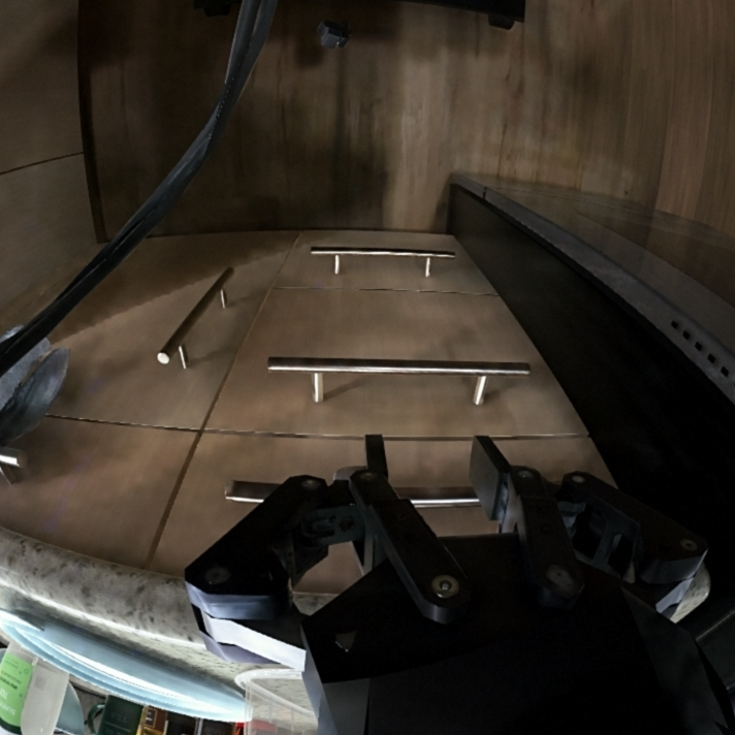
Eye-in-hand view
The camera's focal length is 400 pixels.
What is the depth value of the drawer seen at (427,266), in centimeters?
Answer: 55.8
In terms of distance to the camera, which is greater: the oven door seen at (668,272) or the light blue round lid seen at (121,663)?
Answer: oven door
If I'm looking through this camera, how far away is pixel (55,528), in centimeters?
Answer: 19.0
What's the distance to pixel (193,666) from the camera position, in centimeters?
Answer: 15.5
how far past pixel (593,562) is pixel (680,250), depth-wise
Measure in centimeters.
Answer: 24.7
